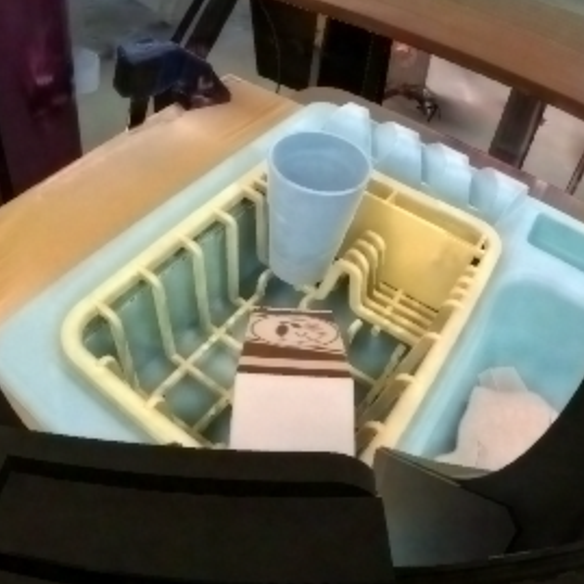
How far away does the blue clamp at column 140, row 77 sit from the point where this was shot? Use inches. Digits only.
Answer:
15.9
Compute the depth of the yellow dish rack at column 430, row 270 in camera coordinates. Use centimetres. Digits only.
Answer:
27.7
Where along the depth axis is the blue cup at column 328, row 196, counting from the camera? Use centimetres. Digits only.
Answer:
22.7
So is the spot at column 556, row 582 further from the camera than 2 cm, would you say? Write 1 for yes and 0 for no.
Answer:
1
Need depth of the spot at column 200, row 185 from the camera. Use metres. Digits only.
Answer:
0.280
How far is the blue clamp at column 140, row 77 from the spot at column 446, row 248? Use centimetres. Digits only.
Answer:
28.6
